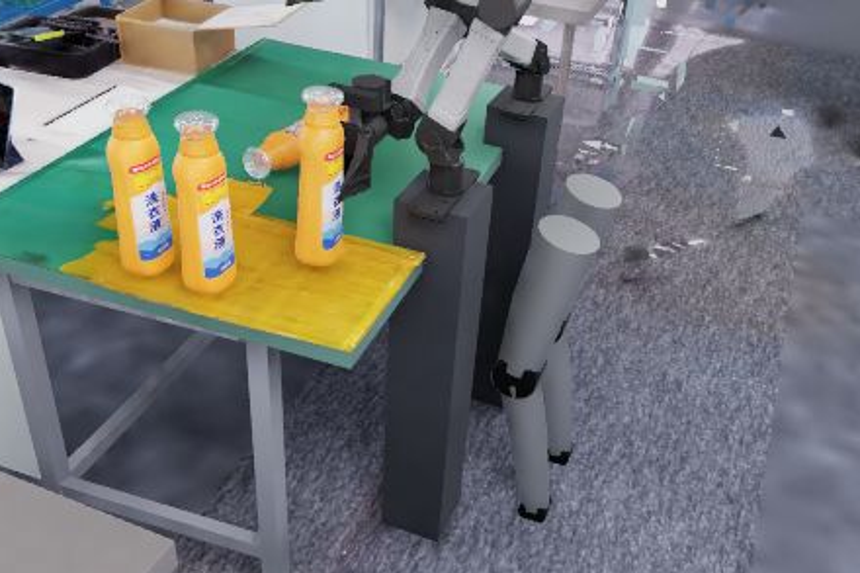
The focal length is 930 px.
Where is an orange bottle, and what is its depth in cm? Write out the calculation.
Position in the image: (311, 220)
Endpoints: (318, 265), (321, 113)
Apparent size = sqrt((321 - 318)^2 + (265 - 113)^2) = 152 px
Real size ≈ 25.7 cm
Distance from the camera = focal length * real size / apparent size = 930 * 25.7 / 152 = 157.2 cm
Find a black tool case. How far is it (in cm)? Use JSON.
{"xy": [43, 51], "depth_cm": 220.9}
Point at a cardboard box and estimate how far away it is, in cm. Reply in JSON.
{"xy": [169, 47], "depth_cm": 228.8}
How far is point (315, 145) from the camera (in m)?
1.457
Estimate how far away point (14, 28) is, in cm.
233.6
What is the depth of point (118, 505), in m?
1.910
